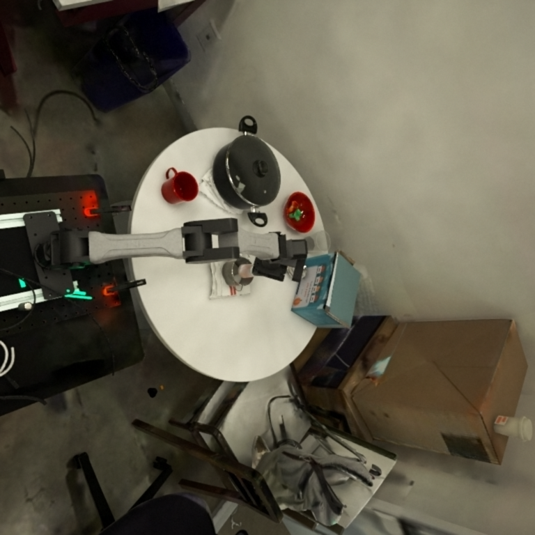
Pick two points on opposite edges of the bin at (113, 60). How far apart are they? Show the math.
Physical span ≈ 50.8 cm
Edges: (85, 95), (174, 24)
Span in the image = √((174 − 85)² + (95 − 24)²) = 114 px
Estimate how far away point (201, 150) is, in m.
1.47
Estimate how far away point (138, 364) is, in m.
2.02
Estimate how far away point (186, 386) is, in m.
2.18
